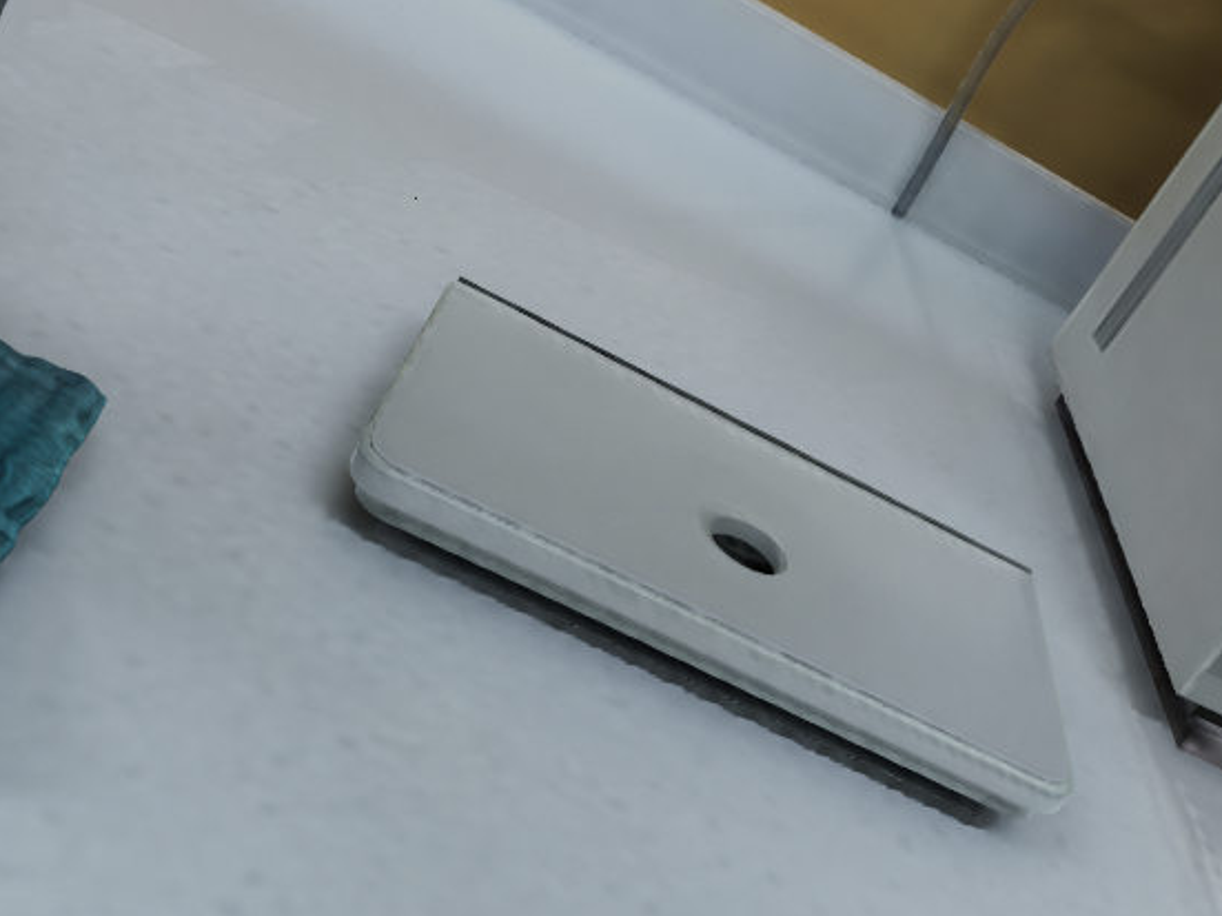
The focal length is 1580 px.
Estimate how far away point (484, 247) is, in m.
0.491
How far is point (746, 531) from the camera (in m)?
0.387
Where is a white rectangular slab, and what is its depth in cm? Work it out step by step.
Pixel: (970, 701)
Endpoints: (388, 388), (1066, 736)
Apparent size = √((1066 - 388)² + (736 - 388)²) = 762 px
Physical size ≈ 17.8 cm
Distance from the camera = focal length × physical size / apparent size = 1580 × 17.8 / 762 = 36.9 cm
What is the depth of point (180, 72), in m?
0.477
